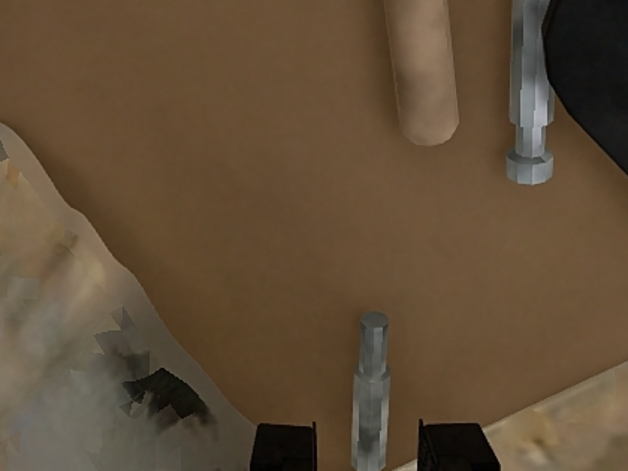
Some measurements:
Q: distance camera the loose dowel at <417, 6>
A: About 13.9cm.
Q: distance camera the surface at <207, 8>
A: About 14.9cm.
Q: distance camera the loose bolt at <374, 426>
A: About 18.0cm.
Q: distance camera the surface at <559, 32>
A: About 13.6cm.
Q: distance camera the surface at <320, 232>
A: About 16.7cm.
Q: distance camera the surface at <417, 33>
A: About 14.1cm.
